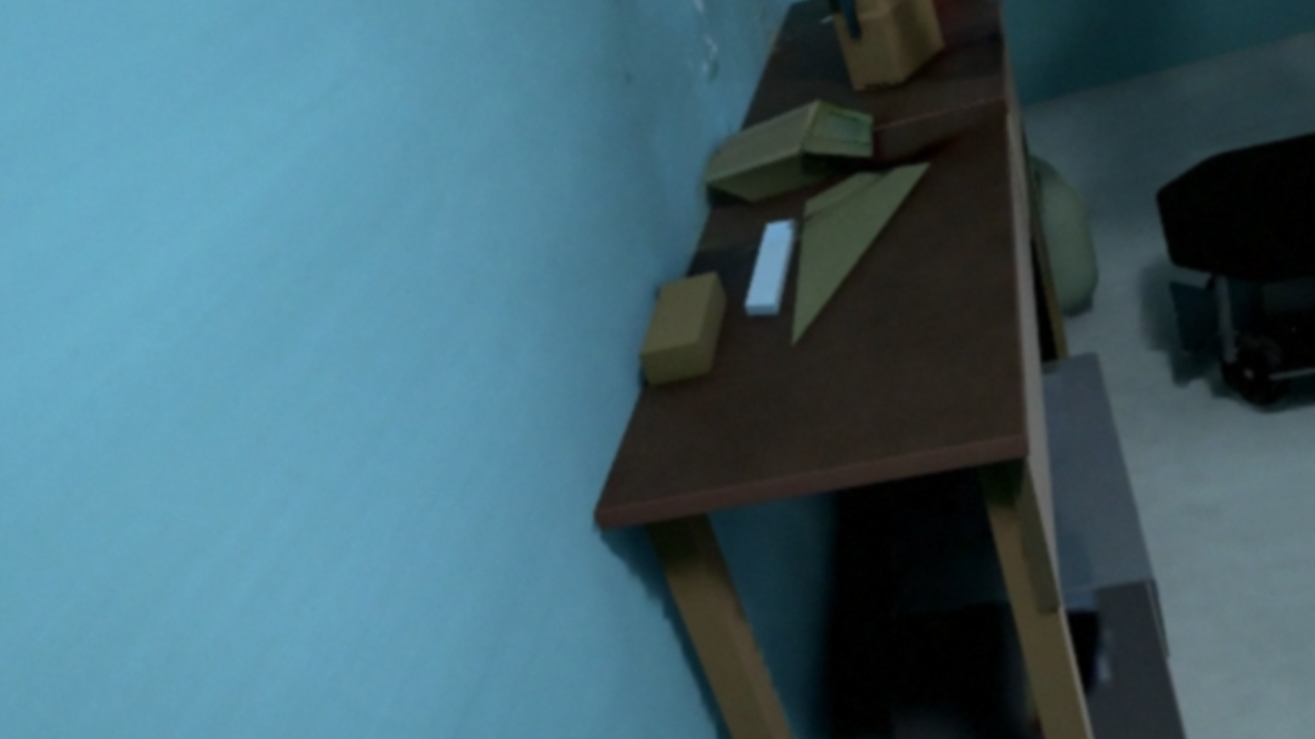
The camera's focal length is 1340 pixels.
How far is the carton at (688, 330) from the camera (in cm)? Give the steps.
True span ≈ 7.8 cm
Edges: (650, 321), (716, 337)
Span in the image = √((716 - 650)² + (337 - 321)²) = 68 px
Distance = focal length · true span / span in the image = 1340 · 7.8 / 68 = 153.7 cm
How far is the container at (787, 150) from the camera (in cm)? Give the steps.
True span ≈ 24.4 cm
Edges: (707, 174), (872, 125)
Span in the image = √((872 - 707)² + (174 - 125)²) = 172 px
Distance = focal length · true span / span in the image = 1340 · 24.4 / 172 = 190.1 cm
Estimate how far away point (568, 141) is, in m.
1.396
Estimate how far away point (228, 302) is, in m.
0.811
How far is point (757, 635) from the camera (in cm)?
175.4
